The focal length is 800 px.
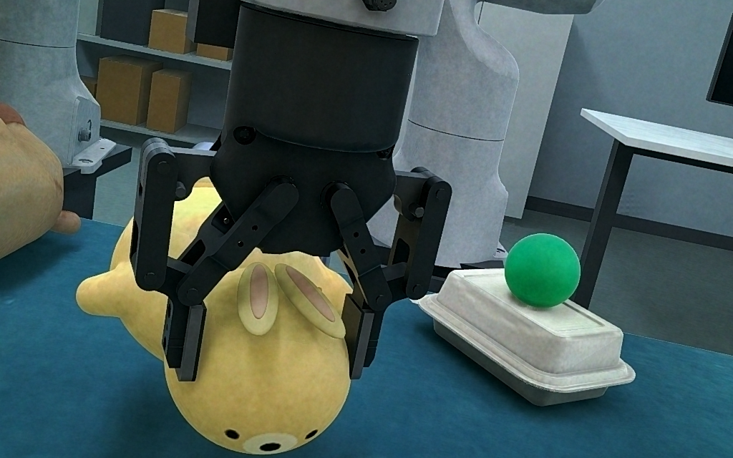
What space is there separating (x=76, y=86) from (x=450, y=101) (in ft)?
1.453

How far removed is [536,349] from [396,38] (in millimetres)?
365

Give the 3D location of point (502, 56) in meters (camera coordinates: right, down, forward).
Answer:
(0.141, -0.179, 0.834)

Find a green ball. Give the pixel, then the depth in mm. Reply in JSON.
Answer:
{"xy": [530, 280], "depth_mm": 645}

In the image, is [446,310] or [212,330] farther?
[446,310]

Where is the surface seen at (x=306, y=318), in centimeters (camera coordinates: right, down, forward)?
(-2.7, 4.0, 35.7)

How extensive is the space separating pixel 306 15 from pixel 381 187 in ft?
0.302

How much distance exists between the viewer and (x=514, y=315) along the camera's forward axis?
641mm

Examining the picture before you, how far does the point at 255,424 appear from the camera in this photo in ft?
1.163

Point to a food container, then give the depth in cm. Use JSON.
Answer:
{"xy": [529, 393], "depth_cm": 61.8}

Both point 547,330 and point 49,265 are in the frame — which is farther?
point 49,265

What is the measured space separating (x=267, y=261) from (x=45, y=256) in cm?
37.9

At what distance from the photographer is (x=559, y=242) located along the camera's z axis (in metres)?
0.655

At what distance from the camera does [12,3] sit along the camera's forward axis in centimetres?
85.4

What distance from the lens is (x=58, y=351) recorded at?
0.558m

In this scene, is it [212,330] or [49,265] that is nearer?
[212,330]

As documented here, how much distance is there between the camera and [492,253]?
2.971 ft

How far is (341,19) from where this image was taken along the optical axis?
11.46 inches

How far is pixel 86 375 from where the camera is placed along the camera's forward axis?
1.756 feet
